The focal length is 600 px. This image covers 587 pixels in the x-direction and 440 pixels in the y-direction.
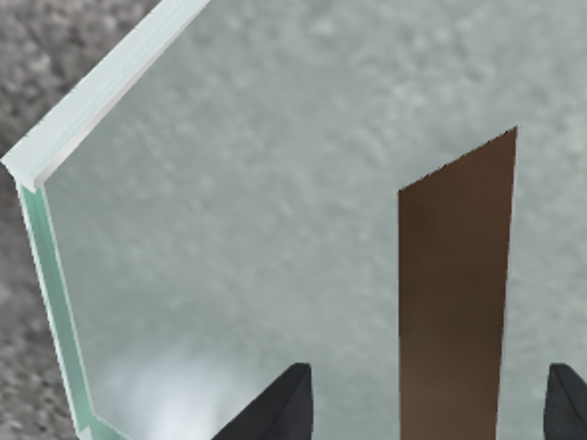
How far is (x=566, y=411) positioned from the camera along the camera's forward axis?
8.7 cm

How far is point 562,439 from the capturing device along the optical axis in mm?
90

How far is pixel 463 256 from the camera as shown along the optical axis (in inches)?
3.69

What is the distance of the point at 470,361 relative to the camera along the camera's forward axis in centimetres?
10.3

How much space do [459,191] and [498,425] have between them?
4.8 cm

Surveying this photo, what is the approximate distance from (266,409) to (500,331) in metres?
0.04

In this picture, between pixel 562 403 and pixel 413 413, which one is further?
pixel 413 413

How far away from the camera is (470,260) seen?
0.307 ft

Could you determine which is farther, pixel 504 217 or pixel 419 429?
pixel 419 429

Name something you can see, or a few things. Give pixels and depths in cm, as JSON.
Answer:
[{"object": "flat brown strip", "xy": [463, 300], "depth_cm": 9.8}]

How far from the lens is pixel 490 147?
3.30 inches

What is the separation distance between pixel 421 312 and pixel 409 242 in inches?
0.53

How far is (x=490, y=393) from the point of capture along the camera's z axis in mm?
106

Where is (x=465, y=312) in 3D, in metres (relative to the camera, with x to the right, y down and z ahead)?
(0.028, 0.015, 0.099)

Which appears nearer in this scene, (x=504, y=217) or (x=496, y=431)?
(x=504, y=217)

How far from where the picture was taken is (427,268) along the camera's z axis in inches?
3.78

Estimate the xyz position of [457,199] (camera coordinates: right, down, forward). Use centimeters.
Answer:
(2.5, -0.3, 8.9)
